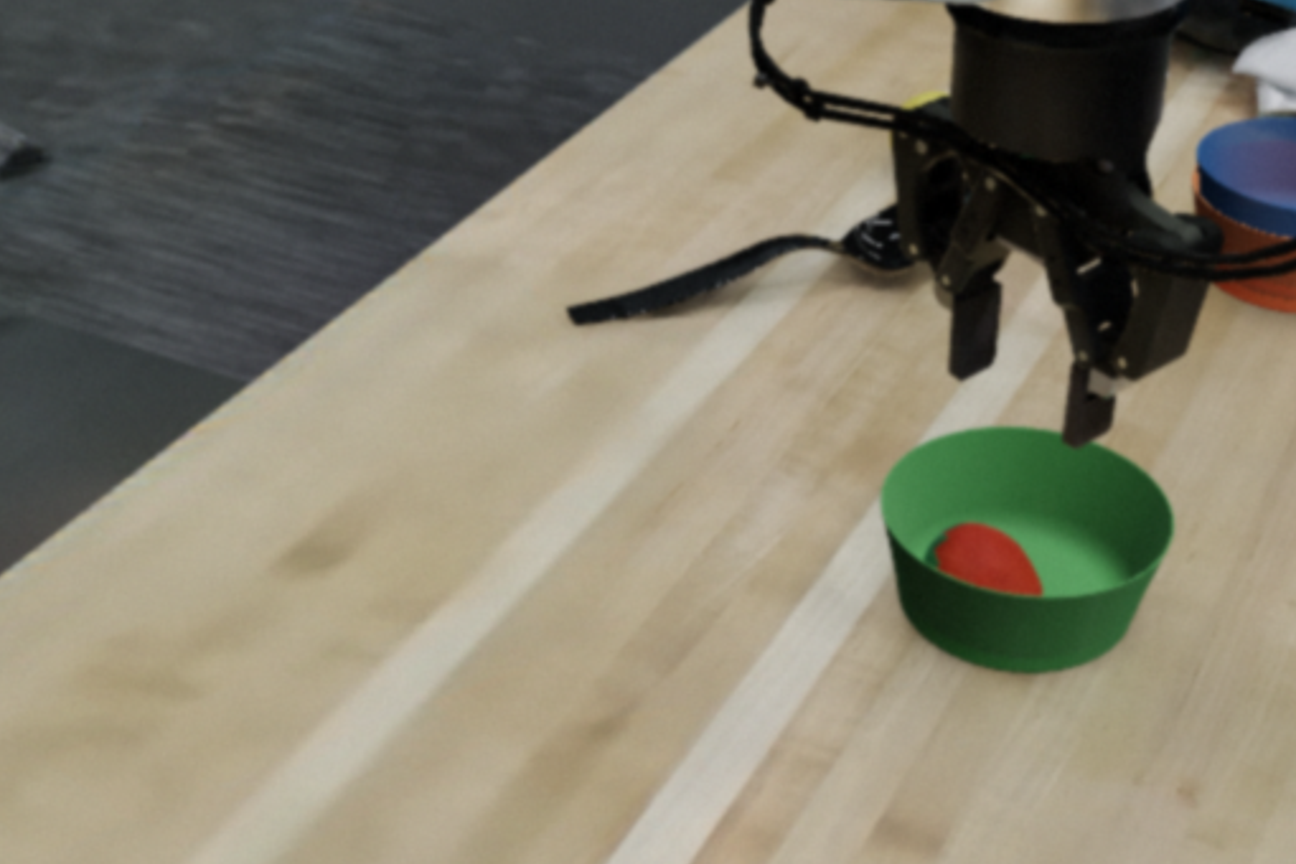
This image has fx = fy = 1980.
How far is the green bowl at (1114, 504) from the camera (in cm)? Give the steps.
Real size ≈ 11.5 cm
Opposite edges: (890, 550), (1168, 550)
Size in the image = 1168 - 890 = 278 px
Depth = focal length * real size / size in the image = 1980 * 11.5 / 278 = 81.9 cm
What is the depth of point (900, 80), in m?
1.269
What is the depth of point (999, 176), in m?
0.712
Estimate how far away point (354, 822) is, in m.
0.723
